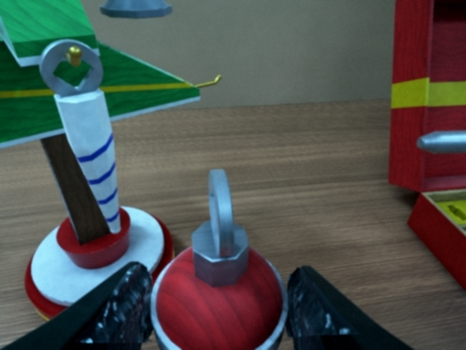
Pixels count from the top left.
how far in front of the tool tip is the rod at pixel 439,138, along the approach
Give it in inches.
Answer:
About 1.2 inches, forward only.
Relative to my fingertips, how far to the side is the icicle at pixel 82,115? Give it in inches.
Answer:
About 1.9 inches left.
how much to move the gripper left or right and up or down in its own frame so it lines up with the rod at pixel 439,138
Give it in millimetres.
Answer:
Shift 75 millimetres right and 35 millimetres up.
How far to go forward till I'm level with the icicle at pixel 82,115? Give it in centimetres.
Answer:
About 3.2 centimetres, forward only.
